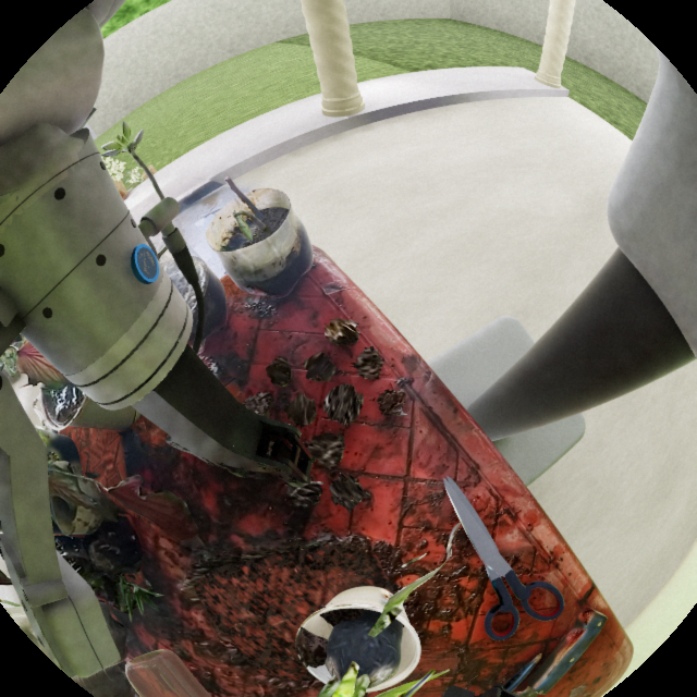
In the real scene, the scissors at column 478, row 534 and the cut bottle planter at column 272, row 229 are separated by 377 mm, point to point.
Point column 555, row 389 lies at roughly 304 mm from the camera.
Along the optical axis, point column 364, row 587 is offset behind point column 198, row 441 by 82 mm.
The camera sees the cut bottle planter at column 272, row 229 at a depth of 307 mm.
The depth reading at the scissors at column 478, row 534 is 219 mm.
